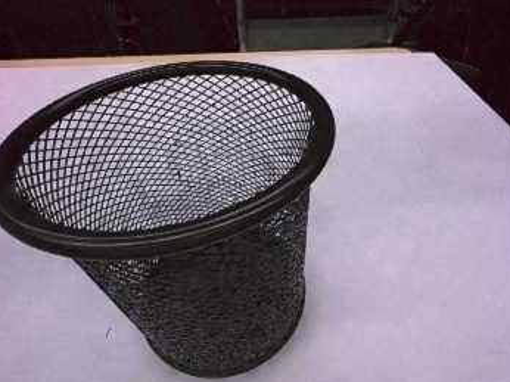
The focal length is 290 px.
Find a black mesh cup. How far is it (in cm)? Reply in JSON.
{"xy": [248, 275], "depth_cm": 7.6}
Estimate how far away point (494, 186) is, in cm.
19.8
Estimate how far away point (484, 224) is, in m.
0.175
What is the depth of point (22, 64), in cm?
48.5
